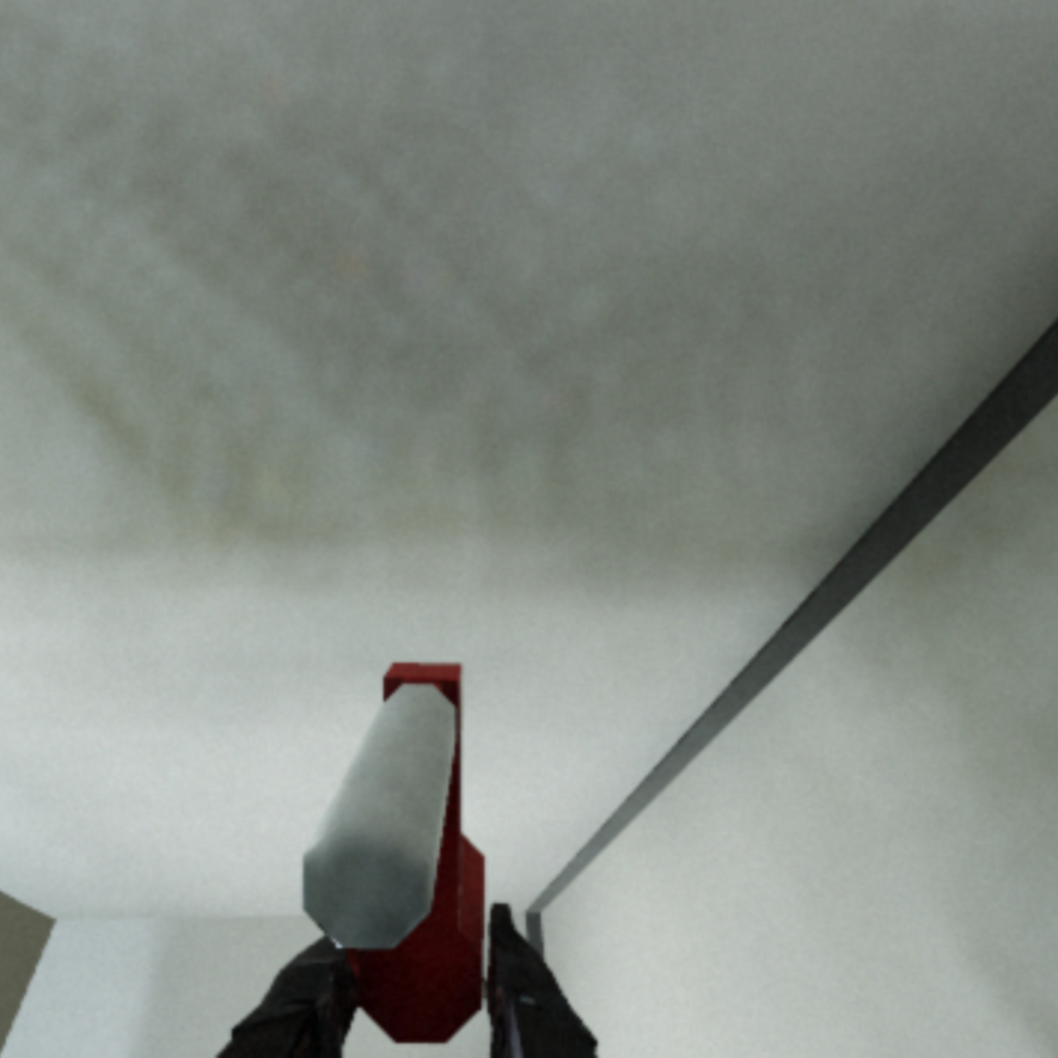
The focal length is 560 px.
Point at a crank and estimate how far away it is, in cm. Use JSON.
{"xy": [367, 881], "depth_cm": 6.4}
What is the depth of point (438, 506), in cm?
101.4
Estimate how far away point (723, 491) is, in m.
1.016
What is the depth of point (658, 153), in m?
0.635
